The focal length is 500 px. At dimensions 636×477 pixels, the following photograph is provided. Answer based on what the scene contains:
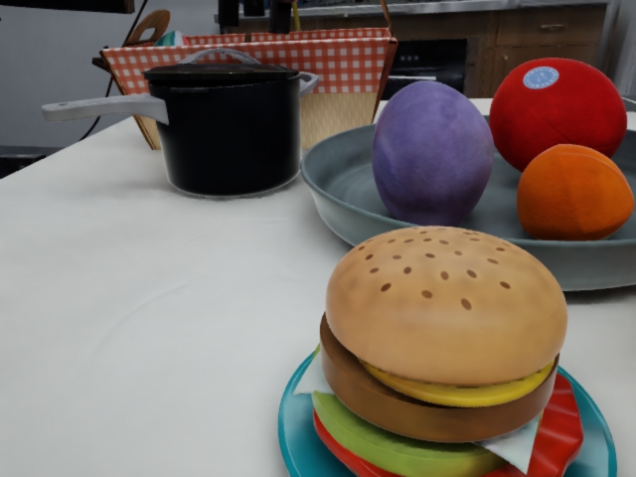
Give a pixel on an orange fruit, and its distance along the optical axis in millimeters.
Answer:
[598, 208], 242 millimeters

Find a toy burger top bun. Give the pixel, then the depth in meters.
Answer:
[383, 307], 0.118 meters

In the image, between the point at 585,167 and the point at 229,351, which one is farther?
the point at 585,167

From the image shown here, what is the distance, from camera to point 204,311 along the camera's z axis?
9.16 inches

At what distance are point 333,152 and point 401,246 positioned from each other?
9.59 inches

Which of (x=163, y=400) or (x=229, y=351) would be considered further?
(x=229, y=351)

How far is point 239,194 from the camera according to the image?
14.31 inches

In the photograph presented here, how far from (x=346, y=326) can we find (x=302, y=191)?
26.0cm

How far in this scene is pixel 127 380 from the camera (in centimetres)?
19.2

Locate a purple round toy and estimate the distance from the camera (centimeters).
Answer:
[450, 146], 24.9 centimeters

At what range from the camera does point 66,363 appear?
0.664 ft

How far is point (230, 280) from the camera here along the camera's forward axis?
25.8cm

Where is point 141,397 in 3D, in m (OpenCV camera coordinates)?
(-0.065, 0.059, 0.183)

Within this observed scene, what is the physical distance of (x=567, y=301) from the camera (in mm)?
228

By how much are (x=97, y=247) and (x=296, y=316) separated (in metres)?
0.147

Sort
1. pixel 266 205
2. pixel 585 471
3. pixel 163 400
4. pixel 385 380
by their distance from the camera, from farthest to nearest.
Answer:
pixel 266 205
pixel 163 400
pixel 585 471
pixel 385 380

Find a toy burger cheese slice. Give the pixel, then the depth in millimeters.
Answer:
(437, 393), 111 millimeters

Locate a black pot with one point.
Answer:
[216,144]

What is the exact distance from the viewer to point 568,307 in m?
0.224

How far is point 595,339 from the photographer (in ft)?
0.665

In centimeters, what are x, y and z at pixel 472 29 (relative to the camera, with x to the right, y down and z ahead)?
(66.2, -89.7, 212.3)

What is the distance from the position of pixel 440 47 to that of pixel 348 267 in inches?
88.59
